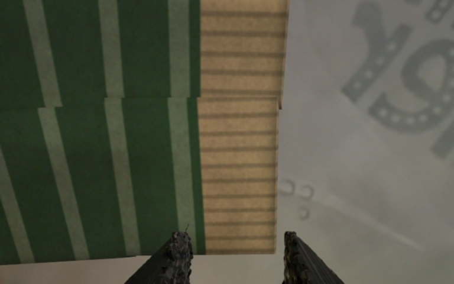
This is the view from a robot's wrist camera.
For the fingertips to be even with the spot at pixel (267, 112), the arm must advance 0.037m.
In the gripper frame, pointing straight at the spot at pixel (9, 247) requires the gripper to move down.
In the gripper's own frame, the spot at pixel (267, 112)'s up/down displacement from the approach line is 0.034m up.
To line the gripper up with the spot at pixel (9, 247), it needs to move 0.105m left.
